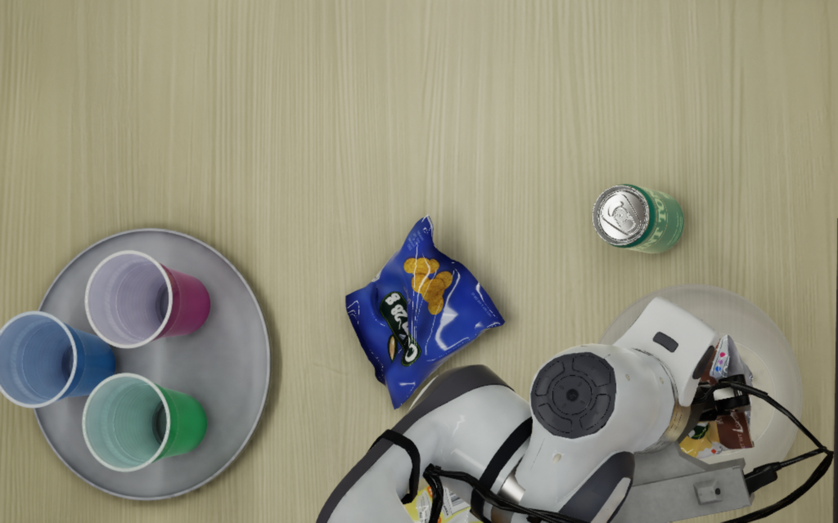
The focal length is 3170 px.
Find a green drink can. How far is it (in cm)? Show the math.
Position in the image: (643, 220)
Edge pixels: (631, 250), (644, 188)
Size in pixels = √((644 − 631)² + (250 − 188)²) = 63 px
Real size ≈ 5.6 cm
Depth = focal length × real size / size in pixels = 3170 × 5.6 / 63 = 281.8 cm
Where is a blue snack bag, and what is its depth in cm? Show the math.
Position in the image: (403, 335)
Edge pixels: (363, 350), (466, 267)
Size in pixels = √((466 − 363)² + (350 − 267)²) = 132 px
Real size ≈ 12.8 cm
Depth = focal length × real size / size in pixels = 3170 × 12.8 / 132 = 307.4 cm
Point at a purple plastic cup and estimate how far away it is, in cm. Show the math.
Position in the image: (167, 301)
Edge pixels: (134, 250), (156, 339)
Size in pixels = √((156 − 134)² + (339 − 250)²) = 92 px
Real size ≈ 8.7 cm
Depth = focal length × real size / size in pixels = 3170 × 8.7 / 92 = 299.8 cm
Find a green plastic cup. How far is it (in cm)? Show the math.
Position in the image: (116, 411)
Edge pixels: (126, 372), (156, 460)
Size in pixels = √((156 − 126)² + (460 − 372)²) = 93 px
Real size ≈ 8.8 cm
Depth = focal length × real size / size in pixels = 3170 × 8.8 / 93 = 300.0 cm
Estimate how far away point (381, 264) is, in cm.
301.0
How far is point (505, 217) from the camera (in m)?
2.965
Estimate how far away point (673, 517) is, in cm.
262.4
